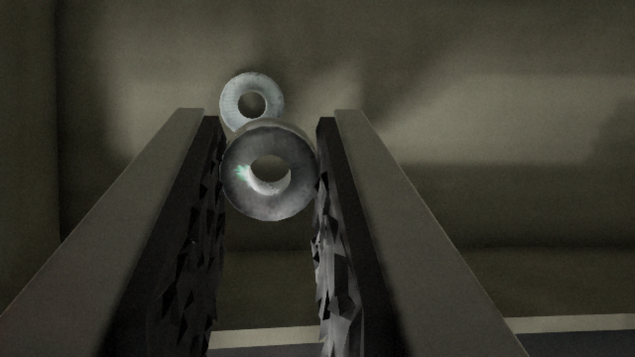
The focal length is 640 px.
### Which of the grey metal nut seen at (252, 146) and pixel (358, 73) is at the front, depth-wise?
grey metal nut seen at (252, 146)

### Give me the direct distance from the grey metal nut seen at (252, 146) to pixel (520, 66). I need it in inches.
3.1

### Is pixel (520, 66) less than 9.5 in away from where the picture was taken? Yes or no?
Yes.

### So how far away from us is pixel (49, 31) in this picture? I need it in inches.
4.8

### distance camera pixel (82, 107)
I need it in inches.
5.0

